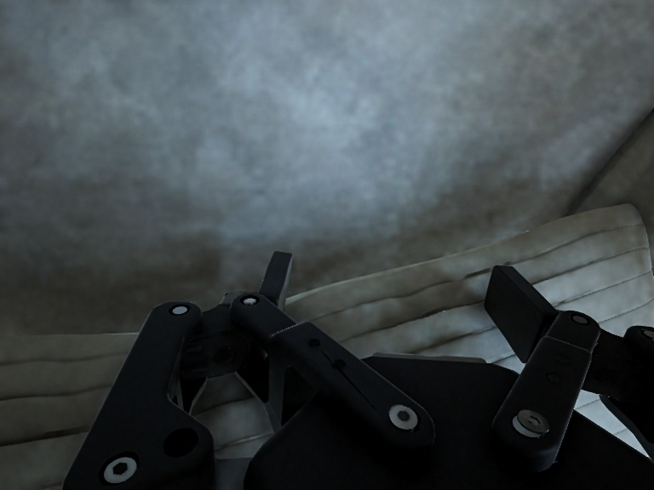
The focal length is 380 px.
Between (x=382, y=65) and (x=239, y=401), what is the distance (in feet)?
0.448

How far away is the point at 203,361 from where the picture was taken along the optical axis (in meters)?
0.110

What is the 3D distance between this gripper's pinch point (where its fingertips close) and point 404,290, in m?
0.014

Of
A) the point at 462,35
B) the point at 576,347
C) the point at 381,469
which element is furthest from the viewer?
the point at 462,35

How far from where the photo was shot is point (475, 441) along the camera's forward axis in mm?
75

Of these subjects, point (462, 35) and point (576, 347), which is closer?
point (576, 347)

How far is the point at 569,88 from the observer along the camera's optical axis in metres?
0.193

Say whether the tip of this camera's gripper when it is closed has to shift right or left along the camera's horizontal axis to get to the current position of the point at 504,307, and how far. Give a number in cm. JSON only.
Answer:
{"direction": "right", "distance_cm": 4.2}

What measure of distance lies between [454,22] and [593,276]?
0.135 meters

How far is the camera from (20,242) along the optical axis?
15.4 centimetres

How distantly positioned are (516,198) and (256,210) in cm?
17.8

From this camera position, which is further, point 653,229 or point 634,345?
point 653,229

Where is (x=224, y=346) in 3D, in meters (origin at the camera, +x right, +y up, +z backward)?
(-0.030, -0.030, -0.110)

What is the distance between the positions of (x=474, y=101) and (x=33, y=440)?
21.1cm

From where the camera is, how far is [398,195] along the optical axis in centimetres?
21.0

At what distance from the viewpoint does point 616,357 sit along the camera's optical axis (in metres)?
0.108

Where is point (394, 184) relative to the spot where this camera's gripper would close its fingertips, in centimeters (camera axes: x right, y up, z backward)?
(1.0, 4.2, -3.1)

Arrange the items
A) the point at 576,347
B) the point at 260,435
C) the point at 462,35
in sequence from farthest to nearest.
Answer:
the point at 462,35, the point at 260,435, the point at 576,347

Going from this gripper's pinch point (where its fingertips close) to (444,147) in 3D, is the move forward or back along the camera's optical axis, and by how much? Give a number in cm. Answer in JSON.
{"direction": "forward", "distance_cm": 2.4}

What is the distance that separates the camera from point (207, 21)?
121mm

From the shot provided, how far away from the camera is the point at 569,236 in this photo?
0.650ft

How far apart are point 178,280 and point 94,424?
0.424 ft

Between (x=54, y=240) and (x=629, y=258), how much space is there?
0.276m

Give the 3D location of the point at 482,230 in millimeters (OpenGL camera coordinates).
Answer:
(111, 11, -269)

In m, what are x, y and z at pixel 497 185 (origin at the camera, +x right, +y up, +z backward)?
(0.107, 0.038, -0.237)

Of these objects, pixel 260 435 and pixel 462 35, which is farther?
pixel 462 35

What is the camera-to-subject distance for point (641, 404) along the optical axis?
11.0 cm
